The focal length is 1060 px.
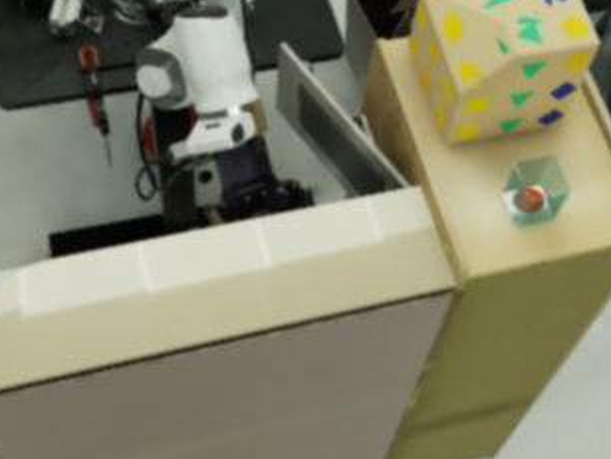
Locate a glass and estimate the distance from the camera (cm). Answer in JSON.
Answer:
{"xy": [522, 171], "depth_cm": 135.2}

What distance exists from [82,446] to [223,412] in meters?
0.198

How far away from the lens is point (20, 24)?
6.087 feet

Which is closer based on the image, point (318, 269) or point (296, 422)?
point (318, 269)

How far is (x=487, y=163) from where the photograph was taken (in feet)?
4.638

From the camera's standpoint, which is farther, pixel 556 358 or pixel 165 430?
pixel 556 358

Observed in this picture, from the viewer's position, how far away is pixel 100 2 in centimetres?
187.3

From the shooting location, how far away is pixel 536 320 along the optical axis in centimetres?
154.8

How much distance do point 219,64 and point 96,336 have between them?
0.381 metres

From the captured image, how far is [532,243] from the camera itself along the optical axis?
1.359 meters

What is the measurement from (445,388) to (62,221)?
1128 millimetres

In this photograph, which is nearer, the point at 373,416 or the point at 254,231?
the point at 254,231

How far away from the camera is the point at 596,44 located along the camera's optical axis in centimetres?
129.7

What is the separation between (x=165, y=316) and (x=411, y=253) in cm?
32.4

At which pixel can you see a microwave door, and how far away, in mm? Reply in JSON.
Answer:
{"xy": [328, 118], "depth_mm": 1519}

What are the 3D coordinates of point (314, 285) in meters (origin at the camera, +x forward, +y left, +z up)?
(1.334, -0.012, -0.070)

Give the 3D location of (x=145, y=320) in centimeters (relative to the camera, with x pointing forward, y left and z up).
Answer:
(129.8, 19.4, -11.1)

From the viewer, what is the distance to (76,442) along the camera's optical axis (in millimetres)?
1451

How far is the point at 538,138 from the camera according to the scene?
1440mm
